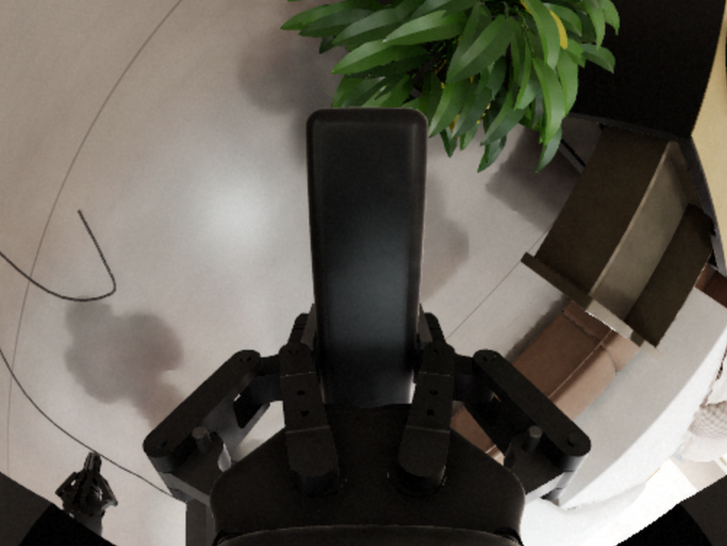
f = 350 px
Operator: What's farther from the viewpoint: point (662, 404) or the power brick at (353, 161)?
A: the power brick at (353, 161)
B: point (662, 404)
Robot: B
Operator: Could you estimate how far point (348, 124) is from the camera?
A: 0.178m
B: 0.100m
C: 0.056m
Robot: B
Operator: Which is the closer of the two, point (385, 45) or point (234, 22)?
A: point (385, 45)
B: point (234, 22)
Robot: A
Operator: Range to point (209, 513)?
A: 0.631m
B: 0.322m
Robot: A
